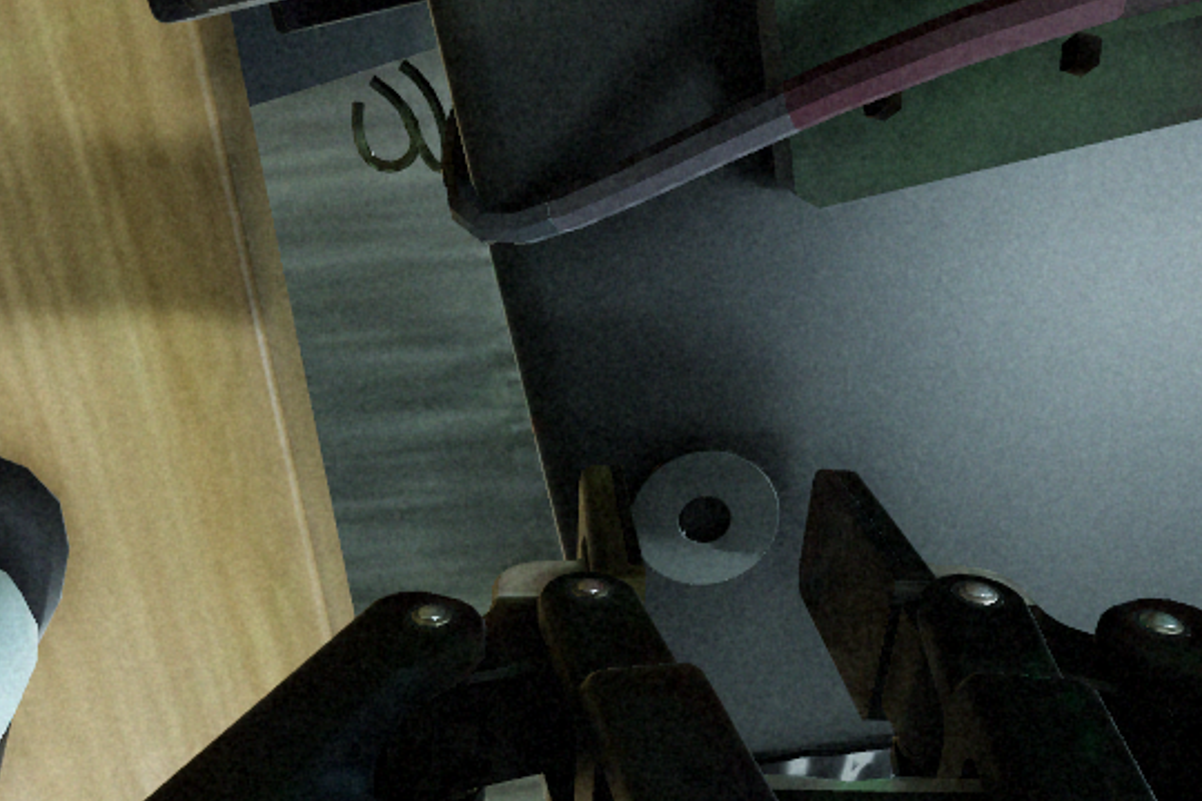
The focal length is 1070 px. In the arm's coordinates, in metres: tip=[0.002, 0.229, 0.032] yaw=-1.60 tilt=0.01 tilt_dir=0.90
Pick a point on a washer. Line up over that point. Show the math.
Washer: pixel (662, 501)
Where the gripper would land: (703, 498)
Error right in the image: about -0.008 m
Error up in the image: about 0.000 m
Image right, in the arm's axes = (cos(yaw), sin(yaw)) = (cos(-1.60), sin(-1.60)) = (-0.029, -1.000)
Image up, in the arm's axes = (-sin(yaw), cos(yaw)) = (1.000, -0.029)
Move = error right * image right + error up * image up = -0.008 * (-0.029, -1.000) + 0.000 * (1.000, -0.029) = (0.000, 0.008) m
New position = tip + move = (0.002, 0.229) + (0.000, 0.008) = (0.002, 0.237) m
Length of the move = sqrt(0.000^2 + 0.008^2) = 0.008 m
Lined up to begin with (within 0.02 m)? 0.008 < 0.02, so yes
